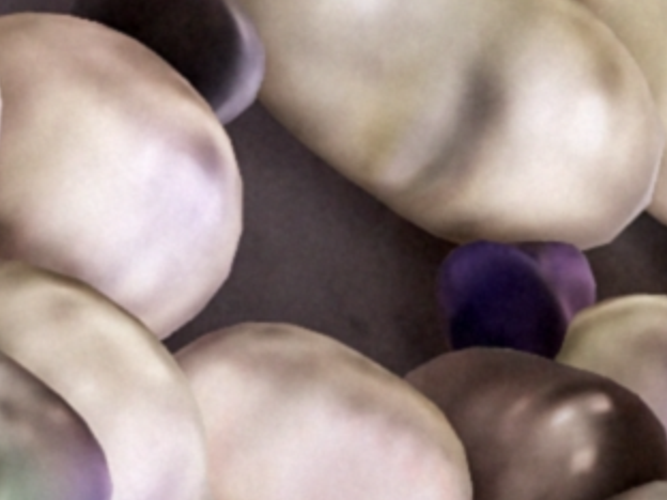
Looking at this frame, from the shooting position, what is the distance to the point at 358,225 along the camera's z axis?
680 mm

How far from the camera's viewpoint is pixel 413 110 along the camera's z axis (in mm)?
665

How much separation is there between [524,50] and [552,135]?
12 millimetres

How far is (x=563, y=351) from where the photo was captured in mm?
669

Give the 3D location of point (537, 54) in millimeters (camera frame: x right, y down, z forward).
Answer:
(27, -26, 674)

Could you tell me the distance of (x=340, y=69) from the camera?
0.661m

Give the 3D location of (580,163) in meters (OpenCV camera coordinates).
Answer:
(0.033, -0.012, 0.676)

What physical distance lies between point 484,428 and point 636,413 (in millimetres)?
19

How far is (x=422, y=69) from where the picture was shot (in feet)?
2.181

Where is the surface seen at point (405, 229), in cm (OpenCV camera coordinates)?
(1.0, -0.3, 68.7)

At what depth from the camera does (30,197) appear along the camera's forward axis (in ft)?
1.951

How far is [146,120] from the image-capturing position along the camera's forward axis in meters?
0.598

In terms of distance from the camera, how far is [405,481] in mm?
603

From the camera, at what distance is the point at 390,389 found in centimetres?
60.6
